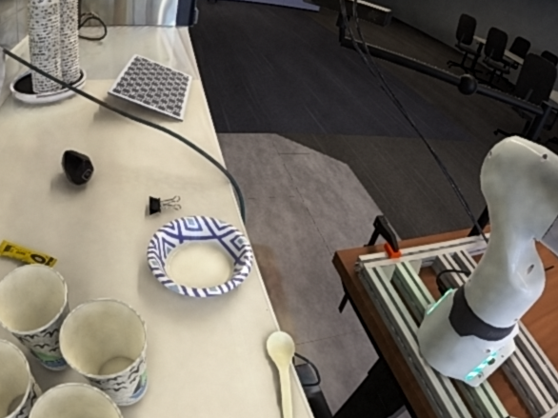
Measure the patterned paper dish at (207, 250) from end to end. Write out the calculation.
True span ≈ 14.8 cm
Opposite edges: (147, 256), (252, 256)
Apparent span = 252 − 147 = 105 px
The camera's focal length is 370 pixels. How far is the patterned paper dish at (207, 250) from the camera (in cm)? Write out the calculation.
Depth = focal length × true span / apparent span = 370 × 14.8 / 105 = 52.2 cm
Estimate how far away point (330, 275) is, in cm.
172.6
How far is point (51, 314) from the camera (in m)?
0.36
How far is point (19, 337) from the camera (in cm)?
27.0
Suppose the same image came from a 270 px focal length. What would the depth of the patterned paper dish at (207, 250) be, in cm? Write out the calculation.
Depth = focal length × true span / apparent span = 270 × 14.8 / 105 = 38.1 cm
